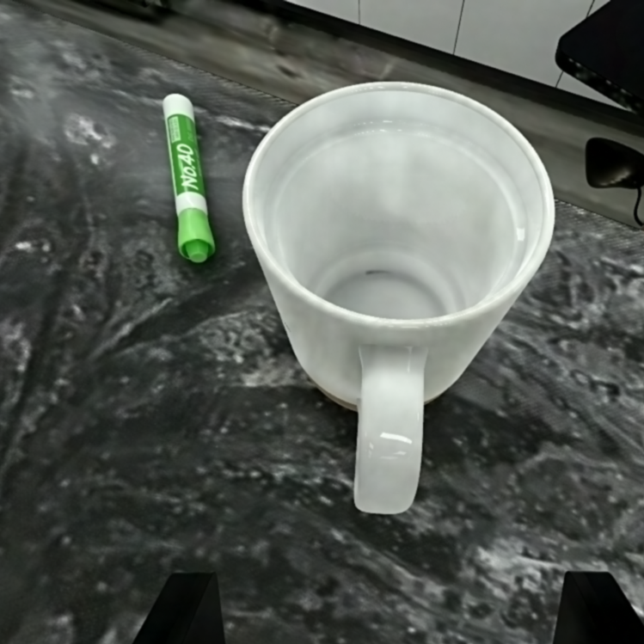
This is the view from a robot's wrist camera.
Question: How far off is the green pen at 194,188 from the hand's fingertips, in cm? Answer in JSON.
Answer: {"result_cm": 23.4}

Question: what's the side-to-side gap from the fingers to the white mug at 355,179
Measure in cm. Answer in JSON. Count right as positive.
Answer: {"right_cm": -0.8}

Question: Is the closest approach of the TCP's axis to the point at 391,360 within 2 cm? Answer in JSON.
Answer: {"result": false}

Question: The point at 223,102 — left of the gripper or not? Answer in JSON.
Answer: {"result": true}

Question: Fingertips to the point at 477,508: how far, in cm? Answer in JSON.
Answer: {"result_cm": 12.4}

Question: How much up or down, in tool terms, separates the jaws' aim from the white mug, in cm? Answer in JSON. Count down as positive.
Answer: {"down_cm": -8.0}

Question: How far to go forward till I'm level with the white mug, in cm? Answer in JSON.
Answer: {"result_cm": 11.1}

